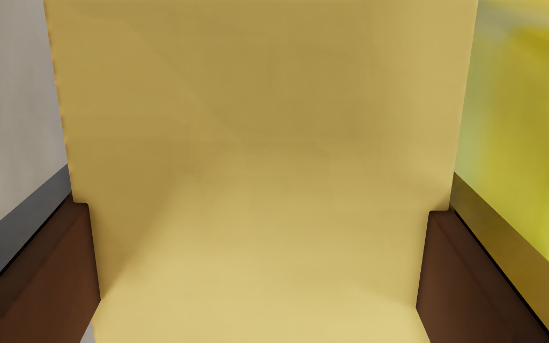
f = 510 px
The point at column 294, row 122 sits 6.0 centimeters from the camera.
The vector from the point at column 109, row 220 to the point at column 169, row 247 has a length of 0.9 centimeters.
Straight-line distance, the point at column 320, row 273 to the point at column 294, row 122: 2.1 centimeters.
